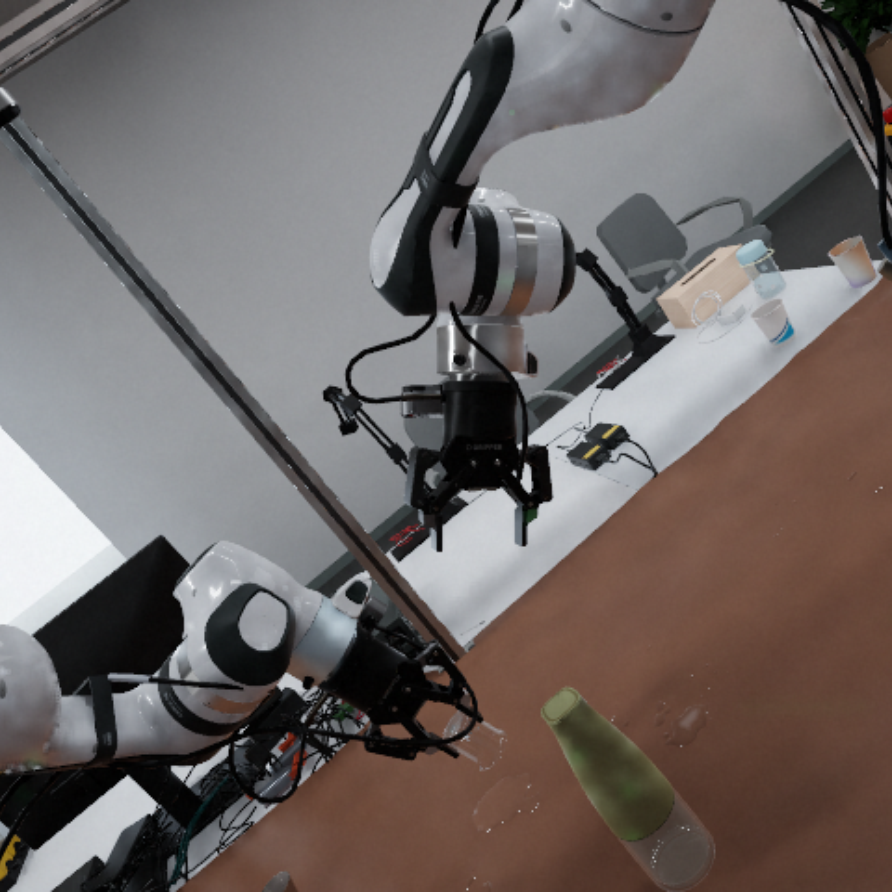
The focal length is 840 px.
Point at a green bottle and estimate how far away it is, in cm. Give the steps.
Pixel: (660, 818)
Edge pixels: (552, 697), (700, 880)
Span in the image = sqrt((700 - 552)**2 + (880 - 697)**2) = 235 px
Real span ~ 23.2 cm
Distance = focal length * real span / span in the image = 840 * 23.2 / 235 = 82.9 cm
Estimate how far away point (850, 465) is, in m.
1.23
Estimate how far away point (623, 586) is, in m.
1.34
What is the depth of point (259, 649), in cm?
77.3
